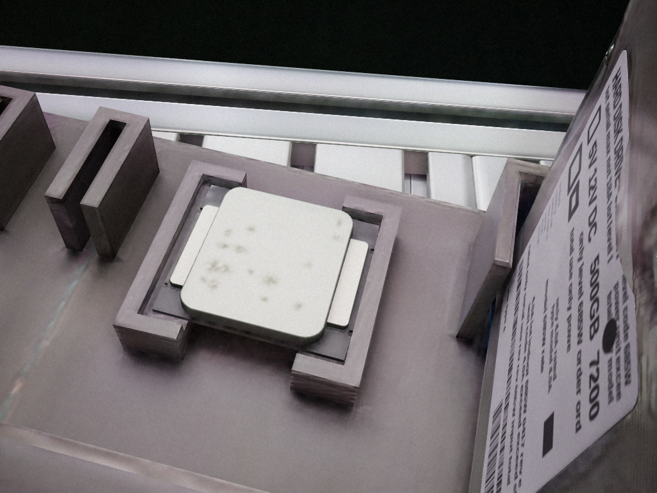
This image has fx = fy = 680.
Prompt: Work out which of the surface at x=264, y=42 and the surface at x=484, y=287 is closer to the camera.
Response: The surface at x=484, y=287

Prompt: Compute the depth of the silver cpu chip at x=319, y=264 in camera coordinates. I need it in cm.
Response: 18.5 centimetres

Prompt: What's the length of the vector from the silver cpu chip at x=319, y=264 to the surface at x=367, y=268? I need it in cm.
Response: 1.4 centimetres

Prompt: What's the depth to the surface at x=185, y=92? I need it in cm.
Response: 25.6 centimetres

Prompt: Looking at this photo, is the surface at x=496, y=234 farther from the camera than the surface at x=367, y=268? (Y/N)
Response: N

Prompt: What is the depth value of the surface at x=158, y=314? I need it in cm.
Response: 18.0 centimetres

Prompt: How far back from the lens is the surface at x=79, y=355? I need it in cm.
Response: 18.2 centimetres

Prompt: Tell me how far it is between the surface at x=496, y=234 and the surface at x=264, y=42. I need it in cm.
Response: 146.5 centimetres

